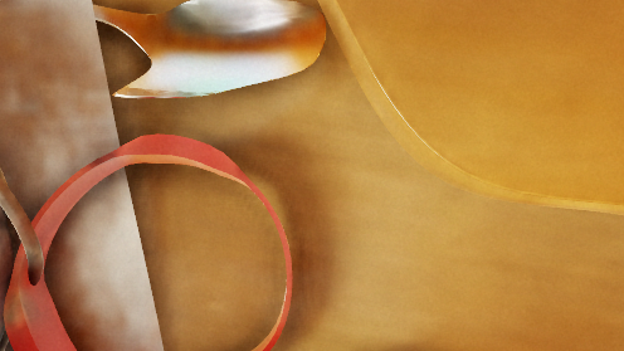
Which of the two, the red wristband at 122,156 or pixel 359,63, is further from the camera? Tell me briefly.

Pixel 359,63 is further away.

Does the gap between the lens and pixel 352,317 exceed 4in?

Yes.

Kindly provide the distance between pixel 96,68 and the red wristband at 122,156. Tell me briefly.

1.6in or so.

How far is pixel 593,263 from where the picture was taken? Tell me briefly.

Approximately 6.4in.

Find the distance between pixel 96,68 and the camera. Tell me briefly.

Somewhere near 6.2in.

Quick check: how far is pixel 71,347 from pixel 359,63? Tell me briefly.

~5.5in

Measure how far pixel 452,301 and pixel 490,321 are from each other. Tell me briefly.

About 0.6in.

